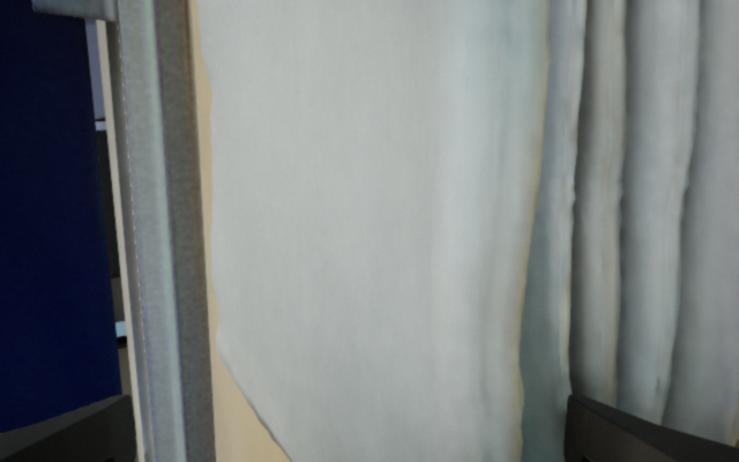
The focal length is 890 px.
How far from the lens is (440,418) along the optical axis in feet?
0.446

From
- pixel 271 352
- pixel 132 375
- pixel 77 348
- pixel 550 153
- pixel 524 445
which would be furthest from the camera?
pixel 132 375

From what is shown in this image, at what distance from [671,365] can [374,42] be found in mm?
95

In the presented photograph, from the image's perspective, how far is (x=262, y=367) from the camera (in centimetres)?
25.5

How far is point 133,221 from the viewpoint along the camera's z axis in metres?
0.882

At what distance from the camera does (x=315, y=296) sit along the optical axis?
0.675ft

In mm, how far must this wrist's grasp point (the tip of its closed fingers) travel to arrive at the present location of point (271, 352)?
64

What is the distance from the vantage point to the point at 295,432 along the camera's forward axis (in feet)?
0.774

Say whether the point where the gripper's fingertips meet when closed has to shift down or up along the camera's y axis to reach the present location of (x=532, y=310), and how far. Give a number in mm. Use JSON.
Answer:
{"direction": "up", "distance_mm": 23}

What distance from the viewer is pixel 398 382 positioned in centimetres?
15.6

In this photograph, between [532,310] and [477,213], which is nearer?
[477,213]

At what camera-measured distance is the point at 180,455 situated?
37.75 inches

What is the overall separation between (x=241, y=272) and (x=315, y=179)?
7.2 cm

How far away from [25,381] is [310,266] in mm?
784

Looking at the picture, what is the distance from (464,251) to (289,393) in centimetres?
12.1

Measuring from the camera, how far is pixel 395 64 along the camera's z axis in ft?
0.473

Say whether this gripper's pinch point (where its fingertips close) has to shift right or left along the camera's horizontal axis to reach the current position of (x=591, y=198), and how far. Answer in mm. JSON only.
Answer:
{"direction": "right", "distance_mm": 49}

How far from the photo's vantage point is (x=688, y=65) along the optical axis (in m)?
0.168

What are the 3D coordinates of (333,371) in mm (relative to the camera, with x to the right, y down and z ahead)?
(-8, 32, 200)

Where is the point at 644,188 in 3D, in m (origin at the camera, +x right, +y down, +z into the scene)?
(0.054, -0.008, 0.175)

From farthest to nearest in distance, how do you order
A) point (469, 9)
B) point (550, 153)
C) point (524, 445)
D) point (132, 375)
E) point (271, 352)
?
point (132, 375) → point (271, 352) → point (524, 445) → point (550, 153) → point (469, 9)

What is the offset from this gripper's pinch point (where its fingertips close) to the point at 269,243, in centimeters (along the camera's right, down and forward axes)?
(-2.2, -3.7, 4.7)

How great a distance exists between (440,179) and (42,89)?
74.6 centimetres

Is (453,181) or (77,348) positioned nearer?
(453,181)

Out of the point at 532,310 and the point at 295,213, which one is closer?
the point at 532,310

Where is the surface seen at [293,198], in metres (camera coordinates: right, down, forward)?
(-0.018, -0.008, 0.211)

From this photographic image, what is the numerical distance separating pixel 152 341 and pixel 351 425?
0.737 meters
